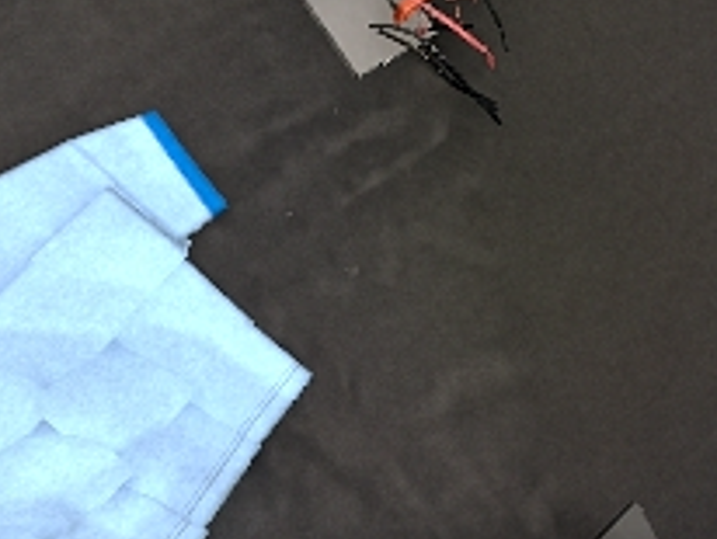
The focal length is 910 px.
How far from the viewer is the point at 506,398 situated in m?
0.785

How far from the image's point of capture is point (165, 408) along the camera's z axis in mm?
688

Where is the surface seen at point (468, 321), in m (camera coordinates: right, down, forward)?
(0.097, 0.044, 0.795)

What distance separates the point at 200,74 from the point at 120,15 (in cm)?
8.4

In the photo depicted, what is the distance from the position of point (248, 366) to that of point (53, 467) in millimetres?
156

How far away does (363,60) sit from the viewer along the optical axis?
826 mm

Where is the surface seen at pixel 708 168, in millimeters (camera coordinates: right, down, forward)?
(367, -106, 924)

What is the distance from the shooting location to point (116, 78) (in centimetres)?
76.3

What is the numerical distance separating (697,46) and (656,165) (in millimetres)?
171

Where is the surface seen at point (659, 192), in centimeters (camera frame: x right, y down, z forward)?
(30.5, -7.8, 89.6)

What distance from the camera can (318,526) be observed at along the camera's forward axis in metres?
0.712

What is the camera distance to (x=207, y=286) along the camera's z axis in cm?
72.9

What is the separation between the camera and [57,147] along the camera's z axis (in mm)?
728

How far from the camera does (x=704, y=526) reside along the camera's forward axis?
80.6cm

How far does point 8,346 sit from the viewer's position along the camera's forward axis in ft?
2.198
